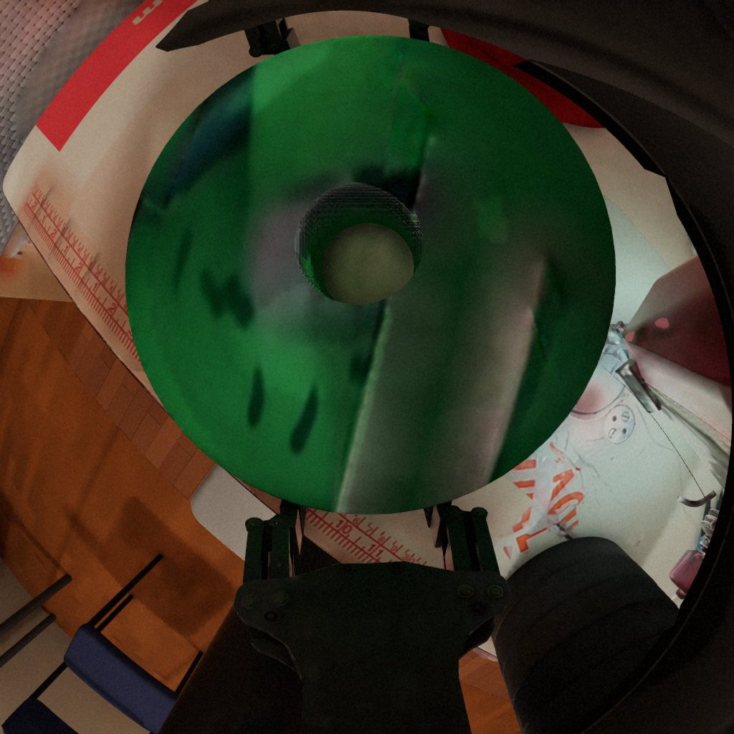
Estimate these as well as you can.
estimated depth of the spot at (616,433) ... 193 mm
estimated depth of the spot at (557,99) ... 157 mm
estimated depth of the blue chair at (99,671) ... 626 mm
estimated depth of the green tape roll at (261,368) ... 137 mm
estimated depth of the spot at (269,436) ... 140 mm
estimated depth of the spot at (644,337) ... 97 mm
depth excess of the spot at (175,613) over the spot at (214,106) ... 985 mm
